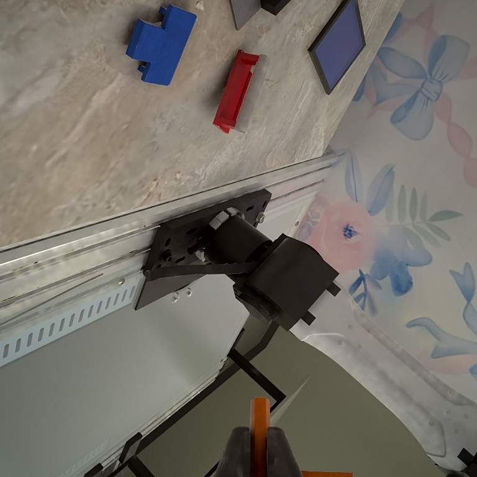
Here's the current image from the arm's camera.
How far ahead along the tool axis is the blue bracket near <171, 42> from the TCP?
26.6 cm
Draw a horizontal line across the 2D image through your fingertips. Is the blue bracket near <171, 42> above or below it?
Above
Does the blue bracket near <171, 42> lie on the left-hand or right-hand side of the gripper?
Left
